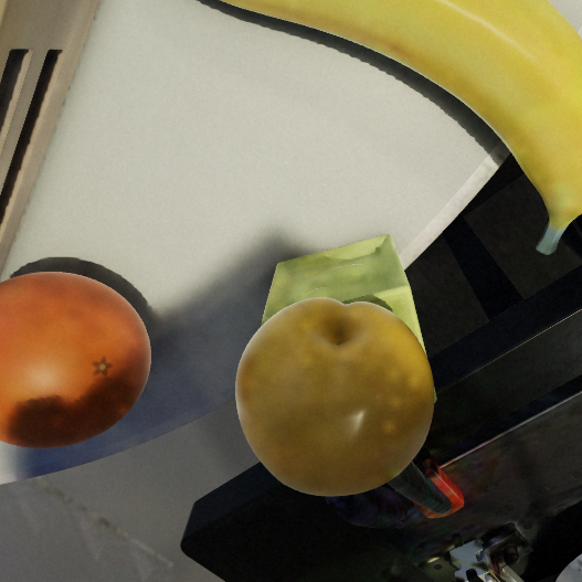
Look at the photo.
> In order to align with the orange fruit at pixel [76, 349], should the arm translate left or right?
left
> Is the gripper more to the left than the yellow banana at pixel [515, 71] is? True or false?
True.
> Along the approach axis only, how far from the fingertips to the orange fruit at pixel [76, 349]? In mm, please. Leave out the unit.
75
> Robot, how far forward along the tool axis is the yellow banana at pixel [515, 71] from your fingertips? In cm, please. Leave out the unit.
9.2
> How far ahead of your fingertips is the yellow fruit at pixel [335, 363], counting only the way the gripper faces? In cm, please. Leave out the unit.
3.8
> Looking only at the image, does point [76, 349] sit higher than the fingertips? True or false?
True.
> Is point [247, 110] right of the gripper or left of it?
left
